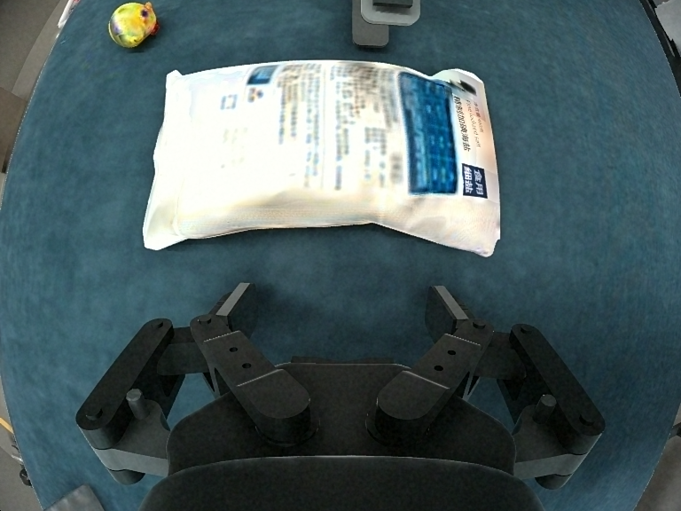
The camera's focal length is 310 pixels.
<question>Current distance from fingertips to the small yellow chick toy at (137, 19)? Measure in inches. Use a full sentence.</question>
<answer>From the fingertips, the distance to the small yellow chick toy at (137, 19) comes to 9.2 inches.</answer>
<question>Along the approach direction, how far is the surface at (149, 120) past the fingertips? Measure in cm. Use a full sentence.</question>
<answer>Along the gripper's pointing direction, the surface at (149, 120) lies ahead of the fingertips by 3.5 centimetres.</answer>
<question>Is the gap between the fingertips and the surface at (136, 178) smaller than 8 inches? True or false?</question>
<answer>true</answer>
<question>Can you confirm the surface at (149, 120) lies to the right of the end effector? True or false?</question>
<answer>false</answer>
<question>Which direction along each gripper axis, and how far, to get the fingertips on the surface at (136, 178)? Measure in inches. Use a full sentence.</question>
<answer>The gripper should go 5.0 inches left, 2.6 inches up and 0.9 inches forward.</answer>
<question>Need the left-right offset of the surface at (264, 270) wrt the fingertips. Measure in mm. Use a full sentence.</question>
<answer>The side-to-side move that centers the gripper on the surface at (264, 270) is 41 millimetres left.</answer>
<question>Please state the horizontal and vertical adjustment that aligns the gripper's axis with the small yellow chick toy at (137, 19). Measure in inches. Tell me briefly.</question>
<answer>You'd move 5.6 inches left and 7.2 inches up.</answer>
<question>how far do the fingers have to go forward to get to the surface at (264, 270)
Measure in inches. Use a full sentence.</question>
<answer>The along-axis distance from the fingertips to the surface at (264, 270) works out to 0.3 inches.</answer>
